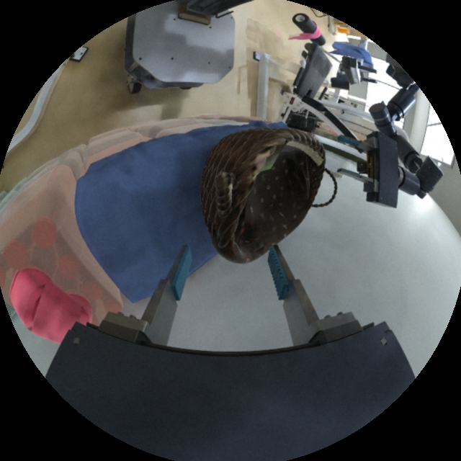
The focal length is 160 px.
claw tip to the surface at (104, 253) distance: 156mm.
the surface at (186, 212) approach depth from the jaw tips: 107mm.
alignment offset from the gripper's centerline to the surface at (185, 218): 69mm to the left, 11mm down.
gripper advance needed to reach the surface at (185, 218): 107mm.
